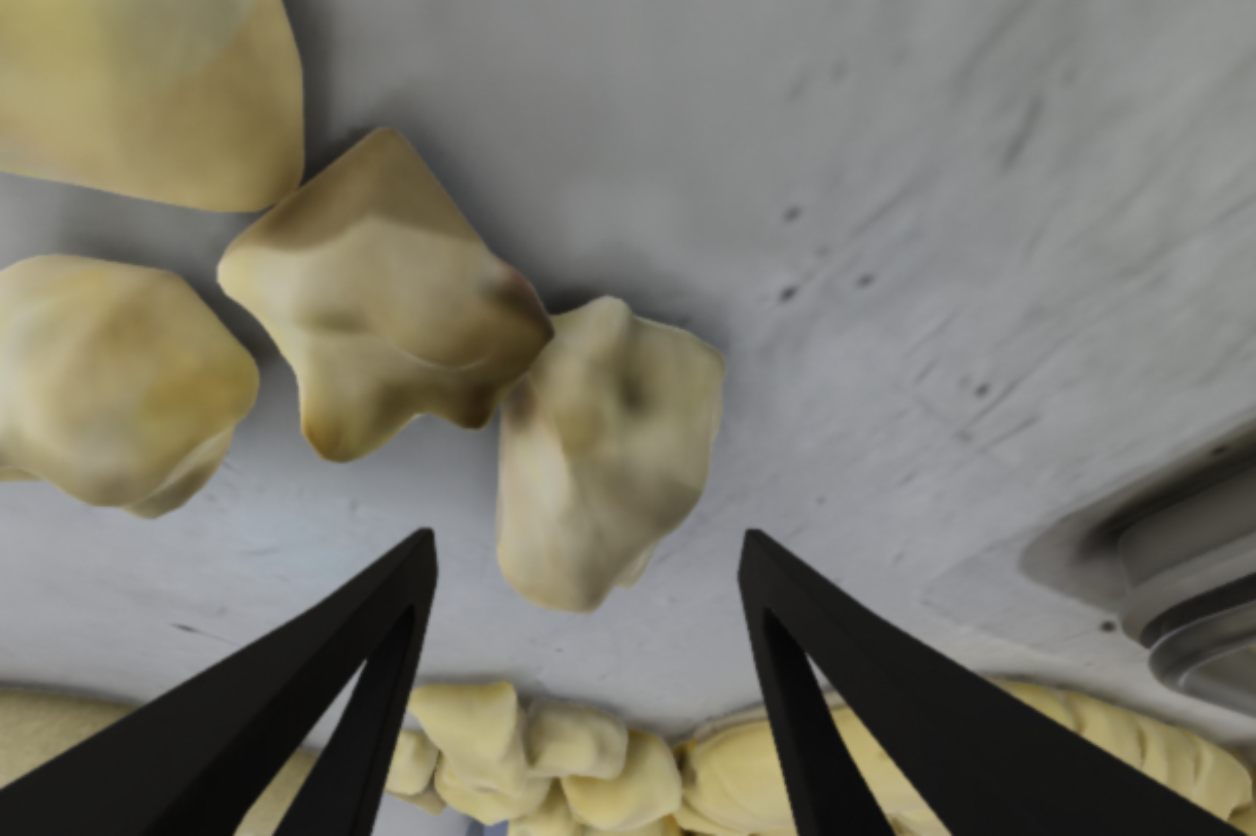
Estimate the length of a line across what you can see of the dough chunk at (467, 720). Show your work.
Physical size ≈ 5.2 cm
Edges: (466, 683), (470, 788)
Size in pixels = √((470 - 466)² + (788 - 683)²) = 105 px
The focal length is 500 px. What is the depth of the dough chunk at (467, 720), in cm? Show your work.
Depth = focal length × physical size / size in pixels = 500 × 5.2 / 105 = 24.8 cm
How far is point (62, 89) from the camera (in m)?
0.065
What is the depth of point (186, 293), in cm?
11.6
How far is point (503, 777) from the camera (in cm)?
24.5
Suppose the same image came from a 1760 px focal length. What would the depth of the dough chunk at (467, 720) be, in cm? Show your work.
Depth = focal length × physical size / size in pixels = 1760 × 5.2 / 105 = 87.2 cm
